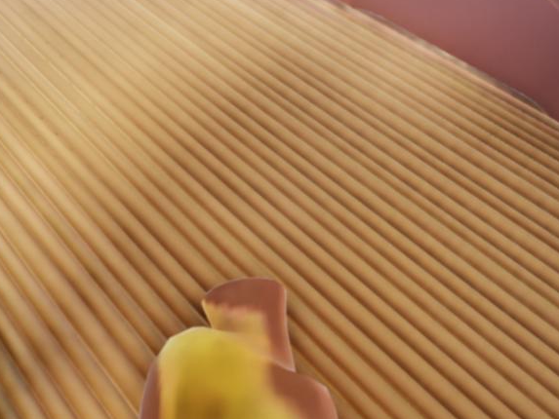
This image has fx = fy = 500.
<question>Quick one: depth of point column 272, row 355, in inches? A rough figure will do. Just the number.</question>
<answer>5</answer>
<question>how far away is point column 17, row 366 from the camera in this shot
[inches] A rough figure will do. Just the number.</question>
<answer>6</answer>
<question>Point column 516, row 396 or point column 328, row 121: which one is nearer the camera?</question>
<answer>point column 516, row 396</answer>
